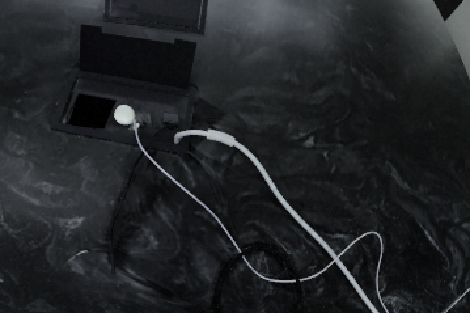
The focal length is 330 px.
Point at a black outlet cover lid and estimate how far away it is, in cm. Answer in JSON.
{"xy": [110, 51], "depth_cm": 53.0}
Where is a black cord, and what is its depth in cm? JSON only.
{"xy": [221, 283], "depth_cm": 41.1}
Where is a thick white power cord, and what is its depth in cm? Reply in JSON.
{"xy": [229, 140], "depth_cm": 49.0}
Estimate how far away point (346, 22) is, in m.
0.735
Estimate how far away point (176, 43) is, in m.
0.520
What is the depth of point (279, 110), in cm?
57.5
